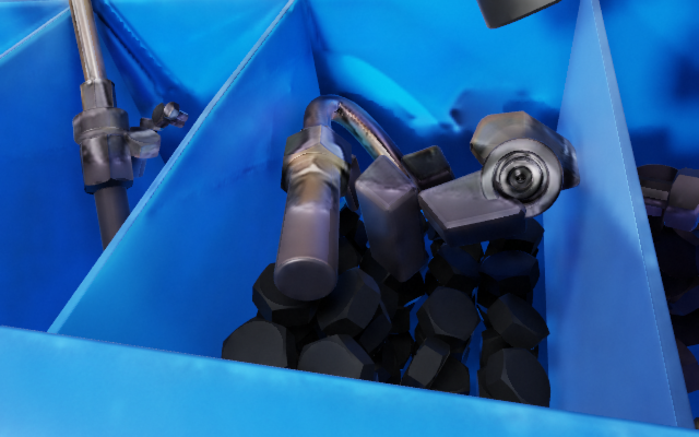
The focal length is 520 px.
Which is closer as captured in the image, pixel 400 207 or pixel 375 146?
pixel 400 207

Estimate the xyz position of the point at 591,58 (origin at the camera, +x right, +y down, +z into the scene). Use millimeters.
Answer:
(73, -48, 156)

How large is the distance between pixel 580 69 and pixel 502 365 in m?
0.102

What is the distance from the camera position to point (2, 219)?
0.199 metres

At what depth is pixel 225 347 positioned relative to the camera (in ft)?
0.471

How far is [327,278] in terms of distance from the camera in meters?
0.136

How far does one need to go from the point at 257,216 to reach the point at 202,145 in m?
0.044

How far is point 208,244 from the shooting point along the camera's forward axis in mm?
150

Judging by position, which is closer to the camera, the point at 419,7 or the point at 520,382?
the point at 520,382

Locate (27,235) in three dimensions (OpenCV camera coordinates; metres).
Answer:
(-0.131, 0.007, 0.210)

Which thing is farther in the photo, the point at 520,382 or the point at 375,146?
the point at 375,146

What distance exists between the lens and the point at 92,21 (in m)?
0.217

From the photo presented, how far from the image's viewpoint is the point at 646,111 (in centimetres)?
21.1

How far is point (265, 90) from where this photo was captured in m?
0.181

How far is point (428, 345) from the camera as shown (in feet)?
0.554

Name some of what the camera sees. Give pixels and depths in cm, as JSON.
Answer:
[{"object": "metal fitting", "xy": [465, 214], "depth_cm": 15.1}, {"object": "dark metal rod", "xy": [96, 92], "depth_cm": 20.7}]

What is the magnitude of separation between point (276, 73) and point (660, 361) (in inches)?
5.99

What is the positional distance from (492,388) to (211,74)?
0.183 m
